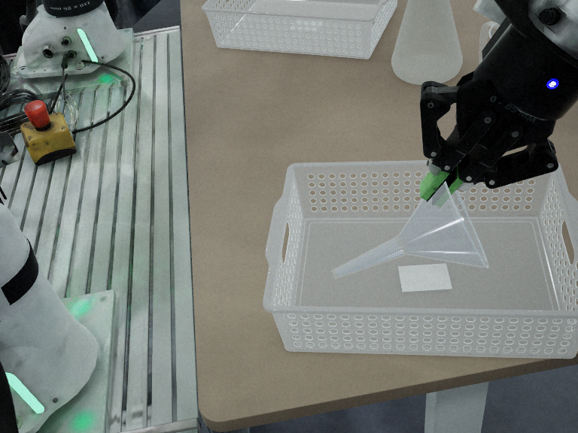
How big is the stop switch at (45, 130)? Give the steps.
Actual size ≈ 10.6 cm
Edges: (35, 100), (55, 160)
Size in the image = √((55 − 35)² + (160 − 100)²) = 63 px
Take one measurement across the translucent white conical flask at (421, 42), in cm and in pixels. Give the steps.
Actual size ≈ 8.9 cm
Edges: (395, 42), (458, 42)
Size in the image = 458 − 395 = 63 px
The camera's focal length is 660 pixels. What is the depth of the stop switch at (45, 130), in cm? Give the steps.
Distance = focal length × actual size / size in the image = 660 × 10.6 / 63 = 111.0 cm
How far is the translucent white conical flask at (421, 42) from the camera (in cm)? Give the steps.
Distance = focal length × actual size / size in the image = 660 × 8.9 / 63 = 93.2 cm
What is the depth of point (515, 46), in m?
0.469
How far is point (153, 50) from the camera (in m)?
1.439
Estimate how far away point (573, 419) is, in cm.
149.7
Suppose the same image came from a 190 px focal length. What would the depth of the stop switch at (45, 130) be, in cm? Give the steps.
Distance = focal length × actual size / size in the image = 190 × 10.6 / 63 = 32.0 cm
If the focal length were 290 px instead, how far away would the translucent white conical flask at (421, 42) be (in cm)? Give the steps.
Distance = focal length × actual size / size in the image = 290 × 8.9 / 63 = 41.0 cm
